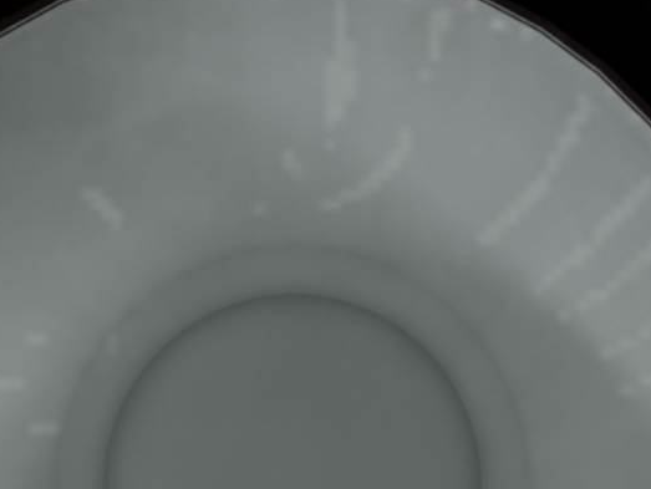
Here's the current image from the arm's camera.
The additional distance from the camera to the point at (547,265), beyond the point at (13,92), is 0.03 m.
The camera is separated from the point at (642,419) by 0.12 m.
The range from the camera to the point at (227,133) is 0.14 m.
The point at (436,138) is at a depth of 0.13 m.
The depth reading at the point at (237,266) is 0.17 m.
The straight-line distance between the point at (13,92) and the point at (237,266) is 0.06 m.
